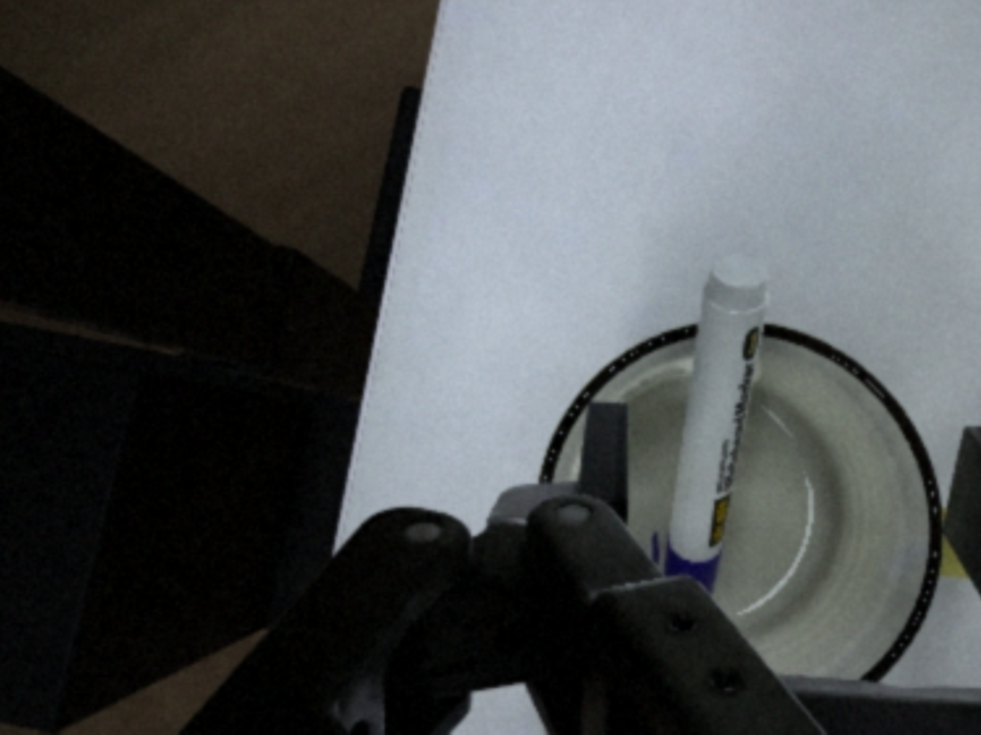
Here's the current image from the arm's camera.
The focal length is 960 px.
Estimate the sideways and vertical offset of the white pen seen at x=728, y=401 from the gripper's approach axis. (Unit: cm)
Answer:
Move 0.5 cm to the left and 1.2 cm down.
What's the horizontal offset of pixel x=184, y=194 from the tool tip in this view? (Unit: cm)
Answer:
It comes to 23.1 cm to the left.
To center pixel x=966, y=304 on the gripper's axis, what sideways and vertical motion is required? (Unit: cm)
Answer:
The sideways and vertical offset from the gripper's axis to pixel x=966, y=304 is 8.4 cm to the right and 1.8 cm down.
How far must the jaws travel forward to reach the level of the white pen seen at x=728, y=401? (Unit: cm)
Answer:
Still 5.2 cm.
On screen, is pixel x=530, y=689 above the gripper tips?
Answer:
No.
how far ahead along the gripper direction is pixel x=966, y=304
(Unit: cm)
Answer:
Roughly 15.3 cm.
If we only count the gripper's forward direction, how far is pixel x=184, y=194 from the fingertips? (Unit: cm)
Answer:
I'd say 26.8 cm.
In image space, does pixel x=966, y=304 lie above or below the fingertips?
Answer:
Pixel x=966, y=304 appears above the fingertips in the photo.
